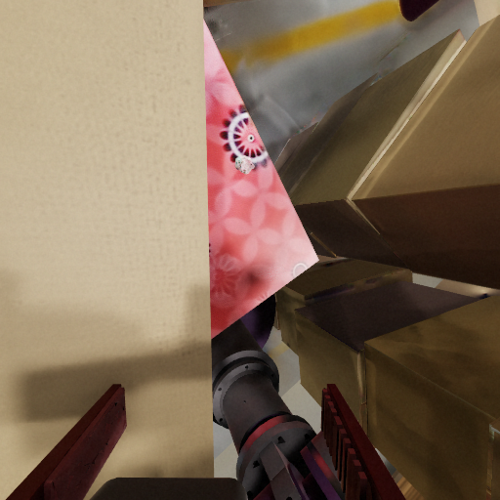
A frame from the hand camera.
<question>What is the projected distance from the fingertips to the point at (136, 372) along the approach direction?</question>
<answer>10 mm.</answer>
<question>what's the forward distance to the point at (125, 122) from the fingertips along the approach axis
a. 24 mm b. 12 mm</question>
<answer>b. 12 mm</answer>
<question>Distance from the jaw tips to the small crumpled wad along the approach axis?
a. 286 mm b. 66 mm c. 32 mm d. 137 mm</question>
<answer>a. 286 mm</answer>
